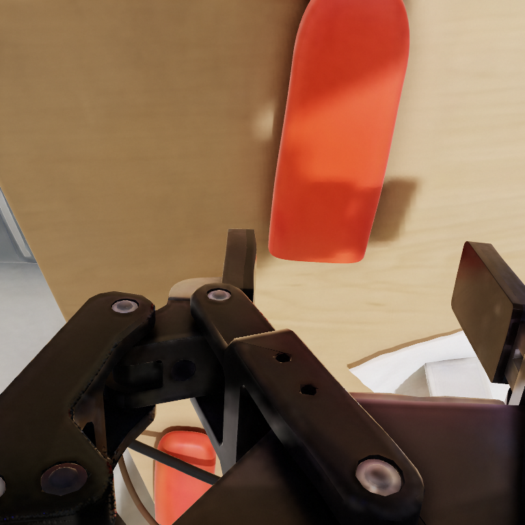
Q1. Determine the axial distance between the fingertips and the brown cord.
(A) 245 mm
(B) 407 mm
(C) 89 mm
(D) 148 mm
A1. (A) 245 mm

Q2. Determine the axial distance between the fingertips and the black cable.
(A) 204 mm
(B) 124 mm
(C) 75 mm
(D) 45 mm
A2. (B) 124 mm

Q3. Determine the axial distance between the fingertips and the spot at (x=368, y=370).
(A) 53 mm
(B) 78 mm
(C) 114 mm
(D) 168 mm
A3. (C) 114 mm

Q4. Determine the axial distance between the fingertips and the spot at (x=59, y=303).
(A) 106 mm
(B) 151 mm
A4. (A) 106 mm

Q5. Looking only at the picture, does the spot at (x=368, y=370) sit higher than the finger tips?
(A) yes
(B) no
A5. (B) no

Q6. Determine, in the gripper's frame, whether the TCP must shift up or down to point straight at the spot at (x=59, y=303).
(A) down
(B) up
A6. (A) down

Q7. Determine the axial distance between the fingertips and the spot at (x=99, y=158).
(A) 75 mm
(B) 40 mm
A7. (A) 75 mm

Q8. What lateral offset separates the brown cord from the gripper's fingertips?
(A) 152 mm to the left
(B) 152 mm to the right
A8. (A) 152 mm to the left

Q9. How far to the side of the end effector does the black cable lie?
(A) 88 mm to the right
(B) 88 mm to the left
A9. (B) 88 mm to the left

